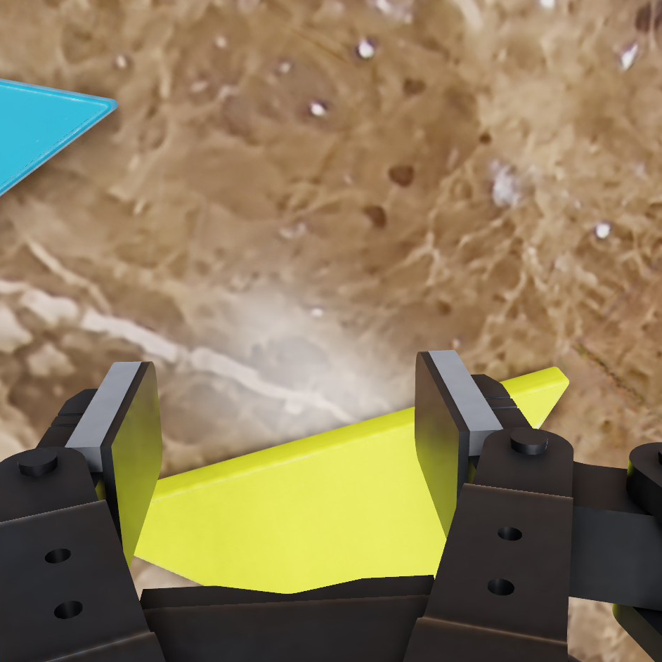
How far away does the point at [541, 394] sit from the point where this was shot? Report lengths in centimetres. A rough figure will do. ~20 centimetres
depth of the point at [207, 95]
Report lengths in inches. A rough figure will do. ~7 inches
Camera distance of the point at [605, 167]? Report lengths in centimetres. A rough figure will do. ~19 centimetres
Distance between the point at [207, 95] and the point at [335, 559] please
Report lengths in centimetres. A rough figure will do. ~12 centimetres
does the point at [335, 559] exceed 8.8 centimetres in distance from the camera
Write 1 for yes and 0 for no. 1
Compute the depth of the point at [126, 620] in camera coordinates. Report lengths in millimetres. ~71 millimetres
